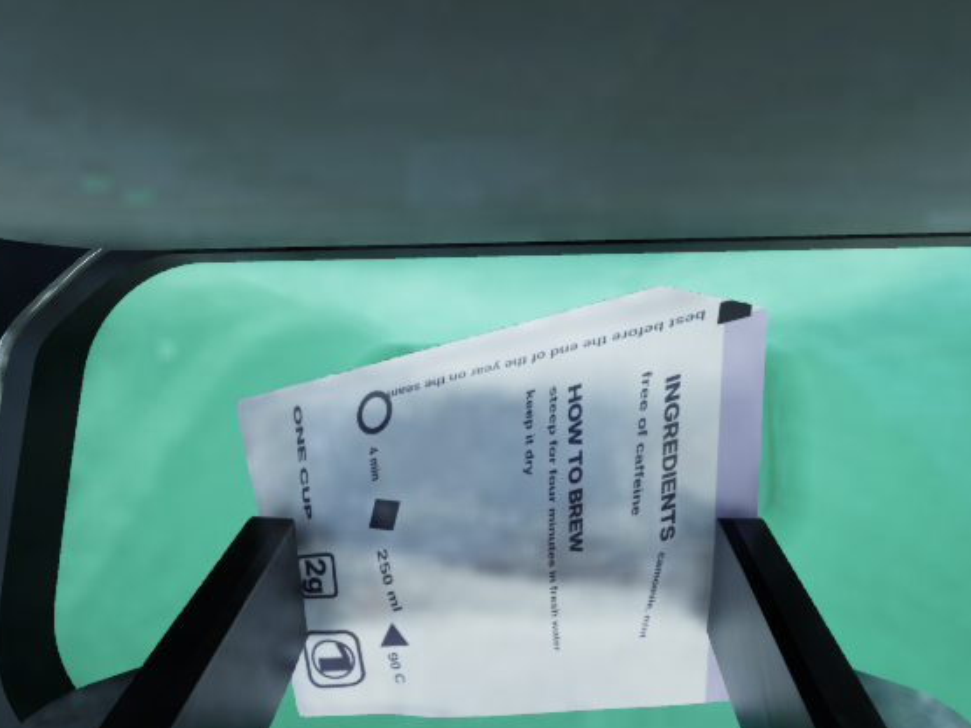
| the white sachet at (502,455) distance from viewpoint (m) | 0.083 |
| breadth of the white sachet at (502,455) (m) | 0.073 |
